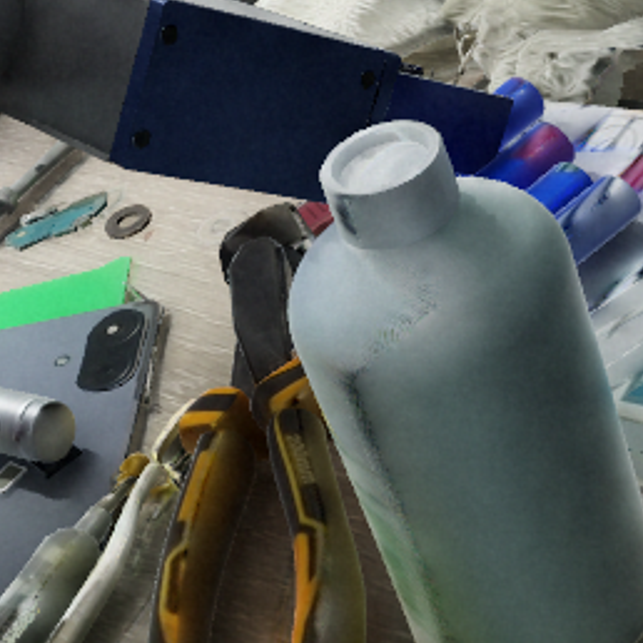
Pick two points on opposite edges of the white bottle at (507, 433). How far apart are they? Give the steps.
Physical size ≈ 6.8 cm
Edge pixels: (354, 490), (613, 395)
Size in pixels = sqrt((613 - 354)^2 + (490 - 395)^2) = 276 px
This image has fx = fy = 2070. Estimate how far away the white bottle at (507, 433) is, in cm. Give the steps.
Depth = focal length * physical size / size in pixels = 2070 * 6.8 / 276 = 51.0 cm
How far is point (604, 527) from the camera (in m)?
0.521
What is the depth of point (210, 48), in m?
0.522
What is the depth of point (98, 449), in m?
0.691
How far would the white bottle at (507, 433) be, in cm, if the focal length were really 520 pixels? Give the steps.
Depth = focal length * physical size / size in pixels = 520 * 6.8 / 276 = 12.8 cm
